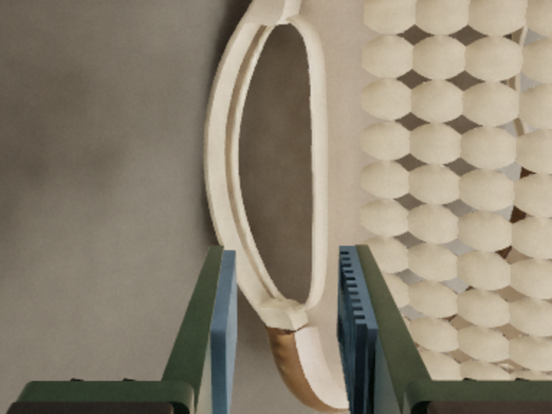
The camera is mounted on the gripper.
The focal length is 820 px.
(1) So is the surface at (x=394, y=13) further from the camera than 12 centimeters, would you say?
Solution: Yes.
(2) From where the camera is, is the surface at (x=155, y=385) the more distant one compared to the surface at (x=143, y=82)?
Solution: No.
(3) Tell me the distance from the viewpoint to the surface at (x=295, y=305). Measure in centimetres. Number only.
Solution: 28.6
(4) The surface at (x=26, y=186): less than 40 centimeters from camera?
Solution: Yes.
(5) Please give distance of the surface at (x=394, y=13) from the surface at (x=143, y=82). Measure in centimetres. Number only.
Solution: 7.7
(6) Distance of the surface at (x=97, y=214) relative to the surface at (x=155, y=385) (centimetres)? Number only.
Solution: 12.6
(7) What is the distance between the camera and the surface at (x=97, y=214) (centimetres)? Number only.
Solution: 24.1
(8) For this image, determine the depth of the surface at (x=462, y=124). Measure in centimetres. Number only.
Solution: 47.5
